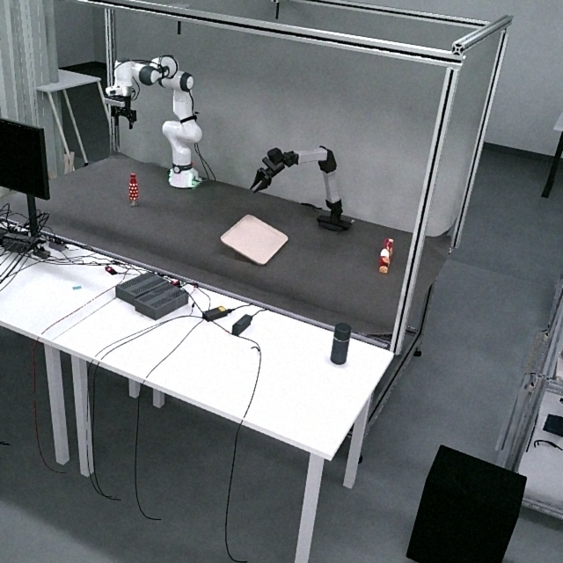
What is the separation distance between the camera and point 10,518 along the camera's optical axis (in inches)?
107.72

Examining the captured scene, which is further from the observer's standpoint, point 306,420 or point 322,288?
point 322,288

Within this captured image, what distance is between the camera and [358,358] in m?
2.688

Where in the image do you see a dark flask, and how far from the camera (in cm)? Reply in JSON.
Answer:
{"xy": [343, 336], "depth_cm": 256.5}

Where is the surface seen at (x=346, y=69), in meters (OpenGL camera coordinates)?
(0.352, 1.153, -3.592)

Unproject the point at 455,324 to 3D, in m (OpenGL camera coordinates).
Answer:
(1.165, -0.286, -4.418)

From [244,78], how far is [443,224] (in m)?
1.448

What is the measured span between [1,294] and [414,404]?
7.180 feet

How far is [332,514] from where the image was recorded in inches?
114.36

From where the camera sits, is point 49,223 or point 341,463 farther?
point 49,223

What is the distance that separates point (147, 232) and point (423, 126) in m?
1.583

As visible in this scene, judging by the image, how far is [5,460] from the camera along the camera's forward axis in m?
3.013

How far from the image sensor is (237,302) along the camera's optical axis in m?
2.995

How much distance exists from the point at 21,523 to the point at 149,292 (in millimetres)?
1086

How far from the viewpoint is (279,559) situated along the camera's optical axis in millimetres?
2674

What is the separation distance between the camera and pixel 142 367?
2.513 metres

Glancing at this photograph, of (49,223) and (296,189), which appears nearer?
(49,223)

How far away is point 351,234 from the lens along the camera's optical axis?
3.733m
